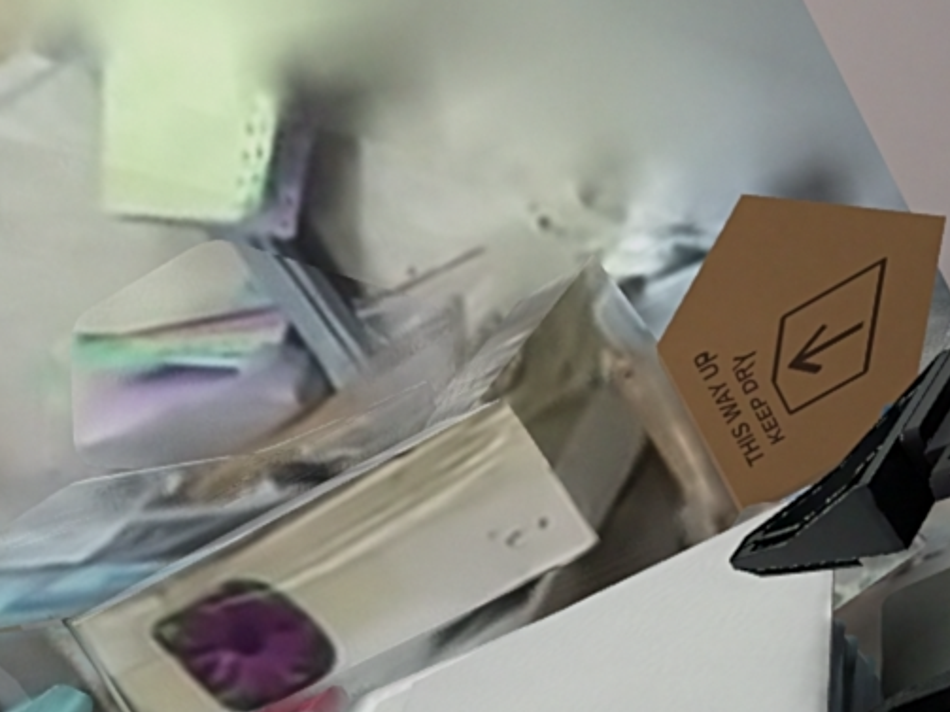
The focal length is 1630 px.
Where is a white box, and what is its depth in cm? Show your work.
Location: (195, 646)
Edge pixels: (105, 683), (553, 469)
Size in the image = sqrt((553 - 105)^2 + (683 - 469)^2) = 496 px
Actual size: about 24.4 cm
Distance = focal length * actual size / size in the image = 1630 * 24.4 / 496 = 80.2 cm
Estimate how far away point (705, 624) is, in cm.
54.3
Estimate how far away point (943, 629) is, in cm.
57.7
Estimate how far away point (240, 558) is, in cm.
77.0
